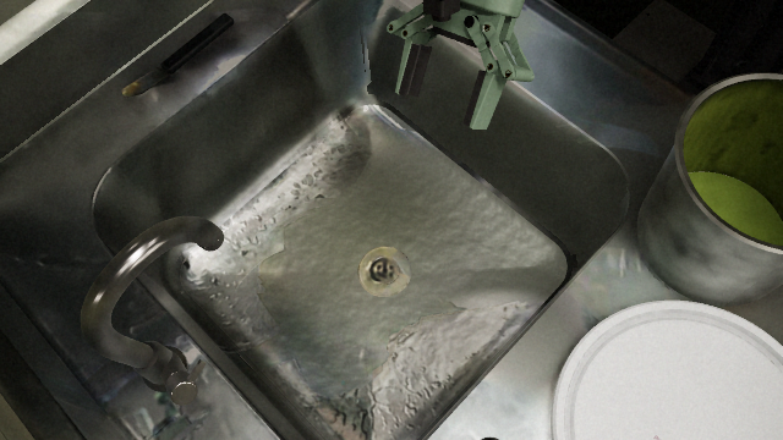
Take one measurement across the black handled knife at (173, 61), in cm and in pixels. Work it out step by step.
Actual size ≈ 18.0 cm
Edge pixels: (126, 97), (232, 17)
Size in pixels = √((232 − 126)² + (97 − 17)²) = 133 px
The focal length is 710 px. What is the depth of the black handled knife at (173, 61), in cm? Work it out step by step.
Distance = focal length × actual size / size in pixels = 710 × 18.0 / 133 = 96.1 cm
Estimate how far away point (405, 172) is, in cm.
117.4
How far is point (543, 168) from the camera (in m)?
1.01
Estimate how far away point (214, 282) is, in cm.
110.6
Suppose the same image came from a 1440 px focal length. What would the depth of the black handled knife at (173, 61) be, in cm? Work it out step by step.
Distance = focal length × actual size / size in pixels = 1440 × 18.0 / 133 = 194.9 cm
